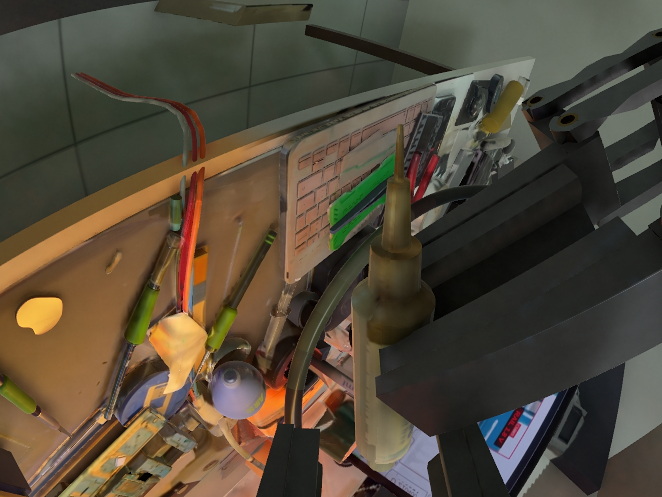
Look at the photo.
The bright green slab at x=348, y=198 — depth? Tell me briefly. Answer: About 36.5 centimetres.
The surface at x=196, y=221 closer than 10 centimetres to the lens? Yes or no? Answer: No
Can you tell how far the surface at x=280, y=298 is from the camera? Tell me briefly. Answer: Estimated at 39.2 centimetres.
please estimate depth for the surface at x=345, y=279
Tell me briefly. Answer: Somewhere near 38.4 centimetres.
